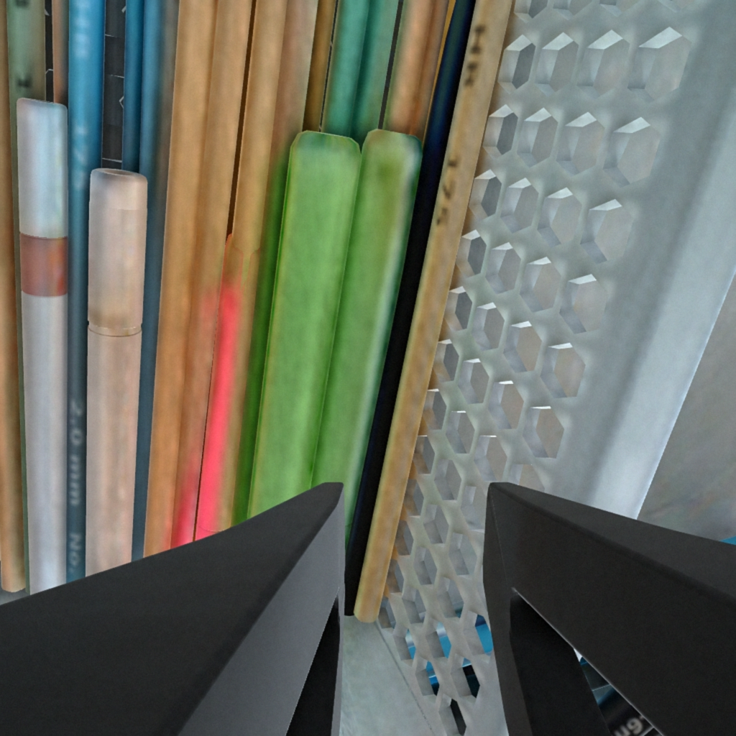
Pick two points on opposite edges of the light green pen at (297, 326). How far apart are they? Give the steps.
True size ≈ 1.7 cm
Opposite edges: (269, 323), (334, 332)
Apparent size = √((334 − 269)² + (332 − 323)²) = 66 px
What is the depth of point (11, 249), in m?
0.146
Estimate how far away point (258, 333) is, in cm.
15.7
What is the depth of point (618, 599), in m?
0.040
